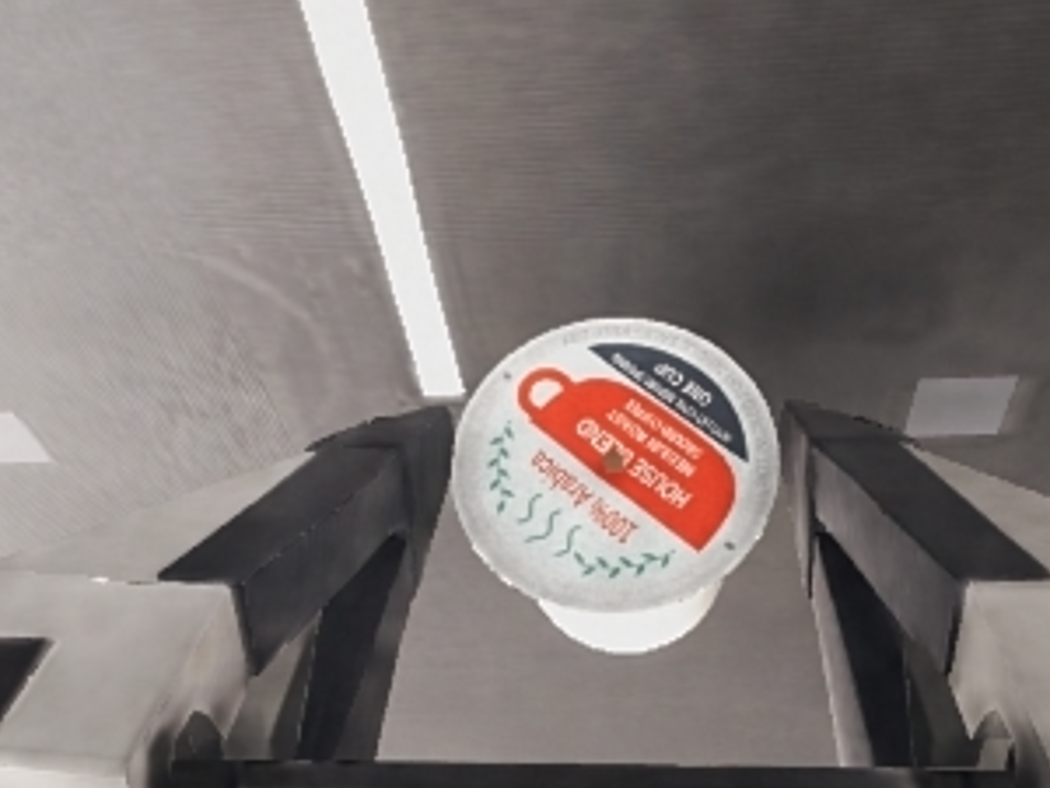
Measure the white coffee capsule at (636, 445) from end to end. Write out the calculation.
Physical size ≈ 5.0 cm
Edges: (518, 589), (717, 347)
Size in pixels = √((717 - 518)² + (589 - 347)²) = 313 px
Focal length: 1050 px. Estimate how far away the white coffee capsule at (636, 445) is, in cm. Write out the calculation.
Depth = focal length · physical size / size in pixels = 1050 · 5.0 / 313 = 16.8 cm
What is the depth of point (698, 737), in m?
0.381
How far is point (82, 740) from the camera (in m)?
0.077
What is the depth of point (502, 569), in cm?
15.6
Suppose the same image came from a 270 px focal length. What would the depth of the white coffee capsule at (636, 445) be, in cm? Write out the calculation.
Depth = focal length · physical size / size in pixels = 270 · 5.0 / 313 = 4.3 cm
